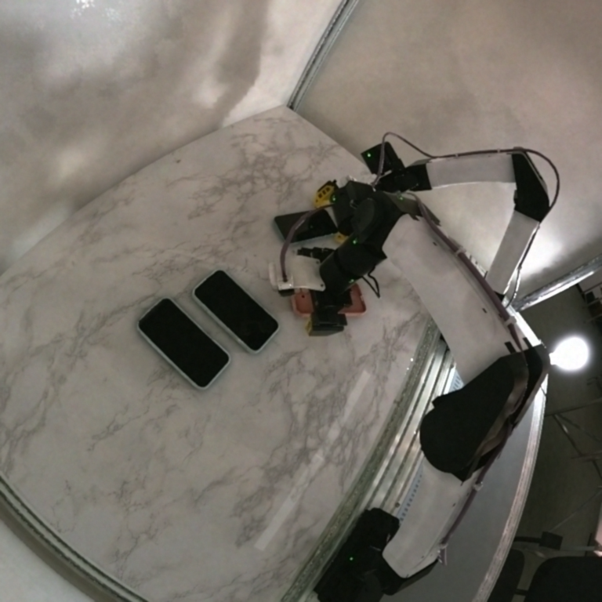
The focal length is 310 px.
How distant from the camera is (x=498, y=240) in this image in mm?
825

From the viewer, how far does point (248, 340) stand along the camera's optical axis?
48.7 cm

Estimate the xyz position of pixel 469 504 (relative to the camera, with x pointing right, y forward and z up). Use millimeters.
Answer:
(172, 231, -208)

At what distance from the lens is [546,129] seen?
521 millimetres

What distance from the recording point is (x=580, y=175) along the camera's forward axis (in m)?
0.530

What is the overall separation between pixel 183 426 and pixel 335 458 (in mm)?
256

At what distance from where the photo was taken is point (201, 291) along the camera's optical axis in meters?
0.485

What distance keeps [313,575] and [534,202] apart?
0.758m

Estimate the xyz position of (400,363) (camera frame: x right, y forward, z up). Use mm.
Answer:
(207, 607, -130)

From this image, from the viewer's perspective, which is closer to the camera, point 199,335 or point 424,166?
point 199,335

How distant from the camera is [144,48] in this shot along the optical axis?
303mm

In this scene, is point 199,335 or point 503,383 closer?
point 503,383

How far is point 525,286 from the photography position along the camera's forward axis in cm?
85.9

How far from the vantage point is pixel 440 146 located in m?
0.741

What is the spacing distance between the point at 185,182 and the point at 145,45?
0.996 ft

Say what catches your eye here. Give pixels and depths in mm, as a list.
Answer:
- black phone (168, 324): 443 mm

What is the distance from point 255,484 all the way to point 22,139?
600mm

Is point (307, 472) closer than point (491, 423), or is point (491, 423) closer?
point (491, 423)
